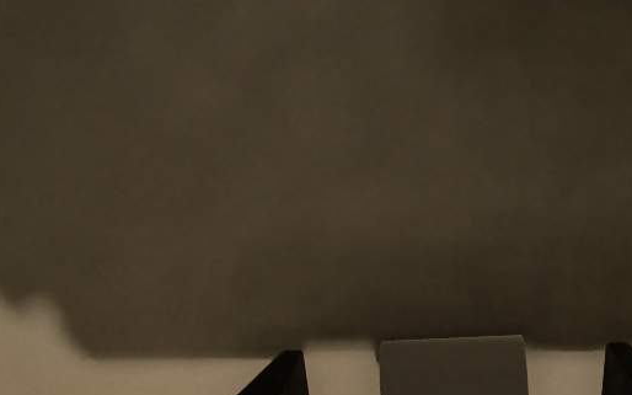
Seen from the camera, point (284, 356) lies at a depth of 115 mm.
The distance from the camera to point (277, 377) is 107 mm.
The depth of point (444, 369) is 118 mm.
